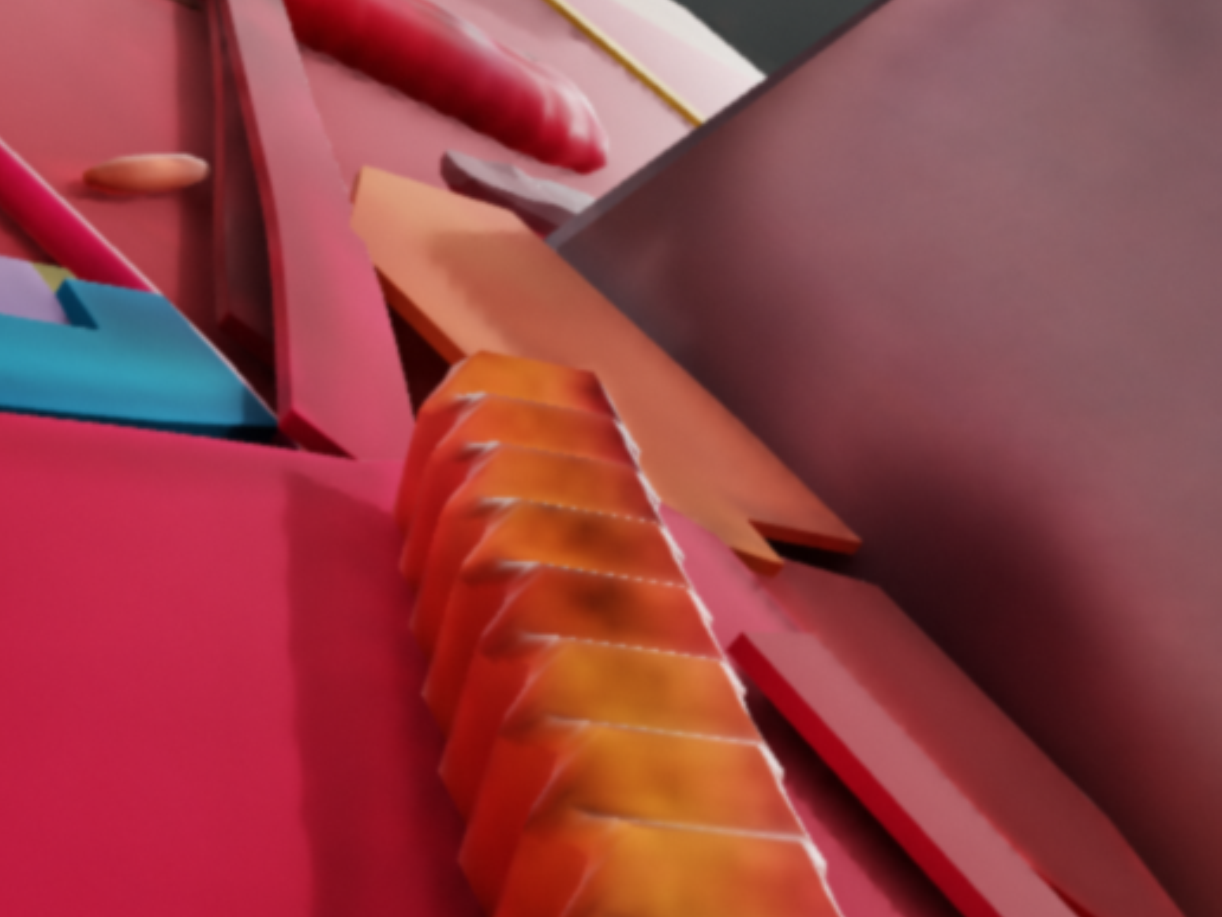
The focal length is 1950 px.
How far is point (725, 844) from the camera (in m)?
0.08
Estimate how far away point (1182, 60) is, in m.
0.20
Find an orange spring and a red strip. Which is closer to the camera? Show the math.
Orange spring: pixel (645, 806), depth ≈ 8.8 cm
Red strip: pixel (1005, 896), depth ≈ 13.1 cm
Comparison: 8.8 < 13.1
Answer: orange spring
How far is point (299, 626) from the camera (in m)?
0.11
